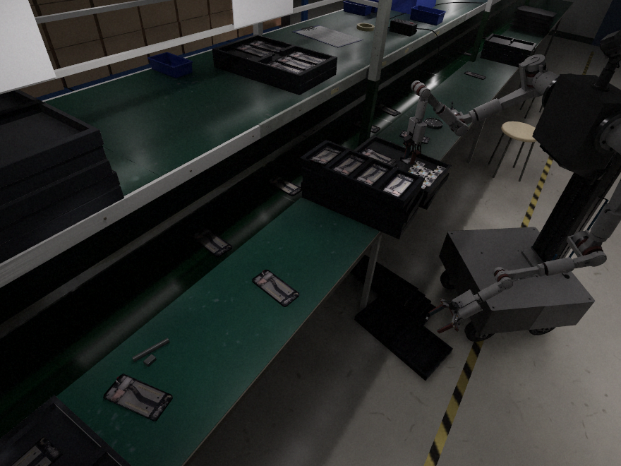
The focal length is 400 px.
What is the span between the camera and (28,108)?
970 mm

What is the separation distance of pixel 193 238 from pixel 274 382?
0.834m

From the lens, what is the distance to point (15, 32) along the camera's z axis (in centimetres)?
79.6

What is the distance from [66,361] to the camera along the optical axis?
120.5cm

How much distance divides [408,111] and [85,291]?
2.064 meters

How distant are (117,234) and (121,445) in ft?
2.683

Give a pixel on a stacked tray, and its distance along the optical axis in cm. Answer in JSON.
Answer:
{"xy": [356, 200], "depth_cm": 165.0}

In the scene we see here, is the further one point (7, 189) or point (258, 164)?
point (258, 164)

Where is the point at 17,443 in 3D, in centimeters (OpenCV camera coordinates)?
(-69.6, 49.9, 102.1)

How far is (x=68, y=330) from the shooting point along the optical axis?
1280 mm

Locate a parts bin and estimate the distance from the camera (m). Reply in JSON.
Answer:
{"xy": [170, 68], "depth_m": 1.577}

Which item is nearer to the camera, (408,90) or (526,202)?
(408,90)

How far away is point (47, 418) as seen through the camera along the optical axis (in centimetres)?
106.5

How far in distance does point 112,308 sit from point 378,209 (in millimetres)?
1013

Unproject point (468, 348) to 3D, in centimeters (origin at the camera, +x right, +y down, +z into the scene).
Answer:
(86.0, 61.9, 212.6)

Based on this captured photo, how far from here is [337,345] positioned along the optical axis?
211.4 cm

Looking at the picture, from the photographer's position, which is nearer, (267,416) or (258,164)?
(267,416)

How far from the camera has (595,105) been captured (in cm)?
134.1

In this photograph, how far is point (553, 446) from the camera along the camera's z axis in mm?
1765
